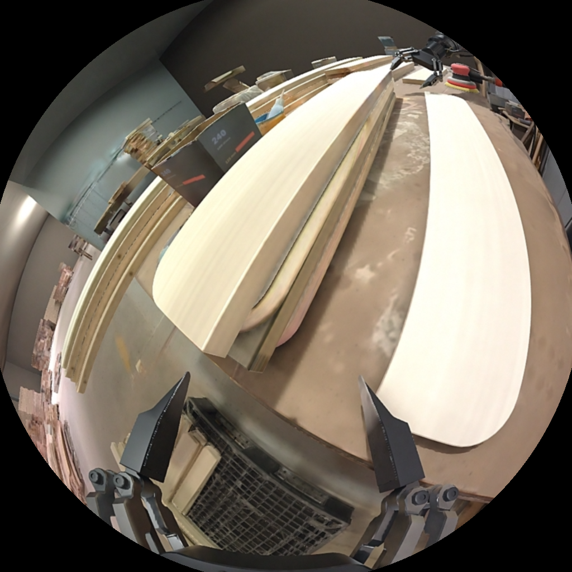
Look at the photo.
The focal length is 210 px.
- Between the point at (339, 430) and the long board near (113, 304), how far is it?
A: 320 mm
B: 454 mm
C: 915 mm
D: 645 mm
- B
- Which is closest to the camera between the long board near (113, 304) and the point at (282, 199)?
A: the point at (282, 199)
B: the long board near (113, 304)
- A
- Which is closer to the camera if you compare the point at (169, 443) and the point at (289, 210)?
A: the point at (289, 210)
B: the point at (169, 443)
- B
